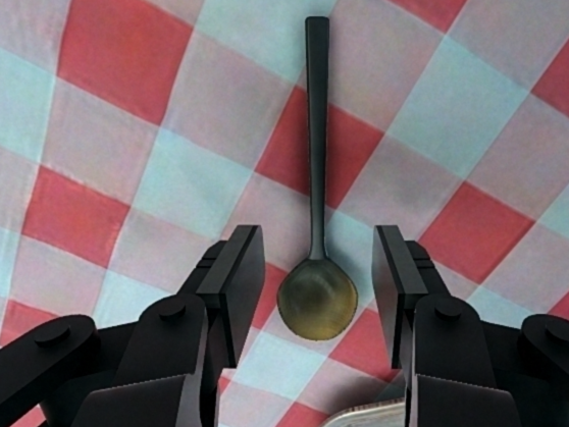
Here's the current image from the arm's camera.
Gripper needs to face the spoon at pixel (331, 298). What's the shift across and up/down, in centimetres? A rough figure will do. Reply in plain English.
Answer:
For the TCP to aim directly at the spoon, the required in-plane correction is 0 centimeters to the right and 5 centimeters down.
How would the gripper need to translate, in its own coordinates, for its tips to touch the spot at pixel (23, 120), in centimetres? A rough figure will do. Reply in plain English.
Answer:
Measured from the fingertips in the gripper frame, the spot at pixel (23, 120) lies 12 centimeters to the left, 4 centimeters up and 5 centimeters forward.
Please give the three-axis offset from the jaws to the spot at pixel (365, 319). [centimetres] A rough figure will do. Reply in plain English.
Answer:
Getting the fingertips onto the spot at pixel (365, 319) requires moving 2 centimeters to the right, 7 centimeters down and 5 centimeters forward.
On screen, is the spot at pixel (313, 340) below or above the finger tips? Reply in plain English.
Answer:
The spot at pixel (313, 340) appears below the finger tips in the image.
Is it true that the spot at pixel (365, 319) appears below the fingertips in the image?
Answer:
Yes.
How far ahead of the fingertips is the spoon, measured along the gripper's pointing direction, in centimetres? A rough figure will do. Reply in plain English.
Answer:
Along the gripper's pointing direction, the spoon lies ahead of the fingertips by 4 centimeters.
